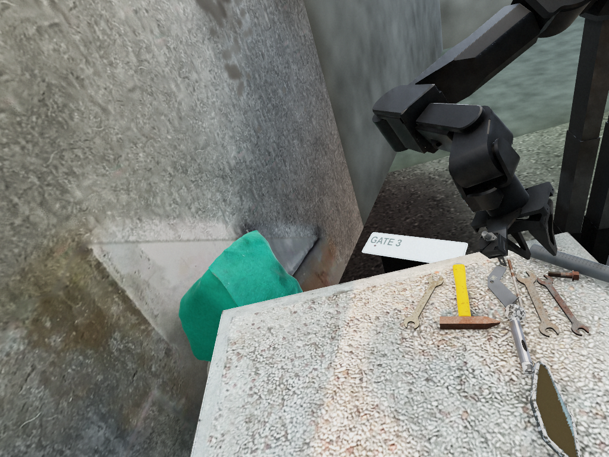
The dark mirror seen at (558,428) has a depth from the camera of 42.9 cm.
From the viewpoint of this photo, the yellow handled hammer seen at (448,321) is 59.5 cm away.
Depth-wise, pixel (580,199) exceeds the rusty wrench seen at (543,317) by 47.2 cm.
